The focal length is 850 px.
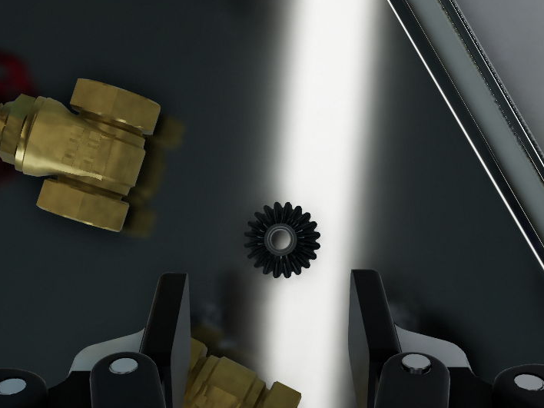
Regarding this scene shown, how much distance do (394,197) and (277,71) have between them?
4.9cm

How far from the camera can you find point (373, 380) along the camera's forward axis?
0.16m

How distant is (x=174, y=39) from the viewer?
246 millimetres

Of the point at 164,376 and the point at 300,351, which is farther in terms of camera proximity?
the point at 300,351

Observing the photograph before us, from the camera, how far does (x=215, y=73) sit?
0.801 feet

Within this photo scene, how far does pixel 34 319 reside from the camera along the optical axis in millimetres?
244

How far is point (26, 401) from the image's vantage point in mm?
140

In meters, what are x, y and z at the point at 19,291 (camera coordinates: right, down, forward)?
(-0.073, 0.025, 0.245)

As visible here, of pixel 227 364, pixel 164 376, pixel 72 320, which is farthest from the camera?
pixel 72 320

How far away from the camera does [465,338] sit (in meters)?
0.23

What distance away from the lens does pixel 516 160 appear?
224 mm

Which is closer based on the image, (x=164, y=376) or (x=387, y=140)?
(x=164, y=376)

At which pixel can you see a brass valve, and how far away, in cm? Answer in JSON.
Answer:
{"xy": [35, 137], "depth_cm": 21.9}

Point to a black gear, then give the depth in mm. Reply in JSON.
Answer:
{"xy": [286, 258], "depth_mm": 230}

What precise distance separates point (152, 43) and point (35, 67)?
3.5 centimetres

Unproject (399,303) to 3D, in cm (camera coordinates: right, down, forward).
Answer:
(3.5, 2.8, 23.6)

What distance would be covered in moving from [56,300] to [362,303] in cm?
10.6

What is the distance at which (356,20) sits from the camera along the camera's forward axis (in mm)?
242

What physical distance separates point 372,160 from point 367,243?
0.02m
